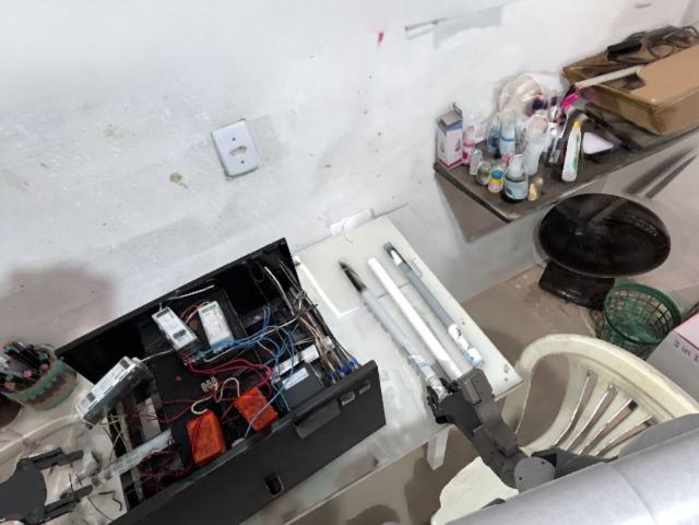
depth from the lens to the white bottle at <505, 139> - 110 centimetres
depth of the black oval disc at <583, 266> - 164 centimetres
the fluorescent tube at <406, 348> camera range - 91 centimetres
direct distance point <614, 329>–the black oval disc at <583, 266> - 27 centimetres
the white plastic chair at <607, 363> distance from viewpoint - 86 centimetres
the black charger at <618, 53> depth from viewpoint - 115 centimetres
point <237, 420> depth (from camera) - 69 centimetres
